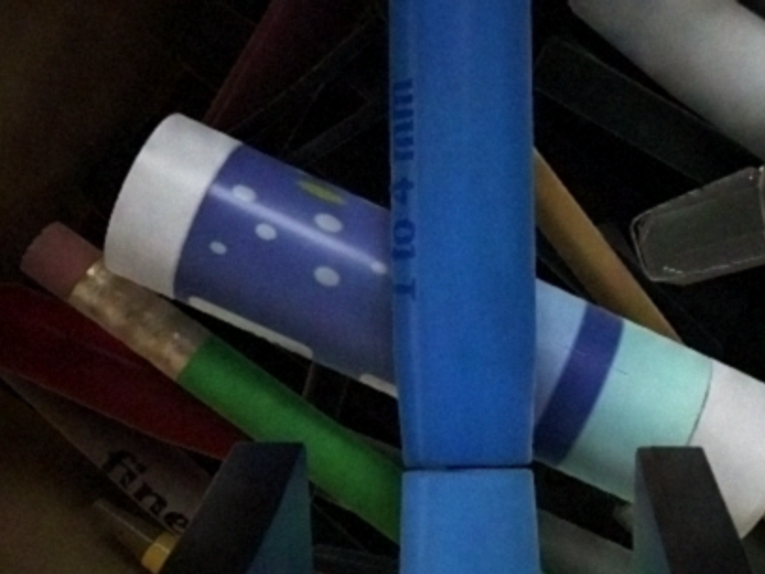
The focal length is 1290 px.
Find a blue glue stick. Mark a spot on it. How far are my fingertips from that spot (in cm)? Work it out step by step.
Where the fingertips would meet: pixel (471, 531), depth ≈ 13.5 cm
Blue glue stick: pixel (320, 307), depth ≈ 16.6 cm
Forward = object depth - fingertip depth = 16.6 - 13.5 = 3.1 cm
Right of the fingertips ≈ -2.0 cm
Down from the fingertips ≈ -2.5 cm
Distance = sqrt(forward^2 + right^2 + down^2) = sqrt(3.1^2 + (-2.0)^2 + (-2.5)^2) = 4.5 cm
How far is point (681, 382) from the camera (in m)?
0.171
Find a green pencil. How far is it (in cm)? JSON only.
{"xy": [151, 317], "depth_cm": 17.8}
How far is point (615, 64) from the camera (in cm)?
21.7
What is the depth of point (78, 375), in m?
0.199
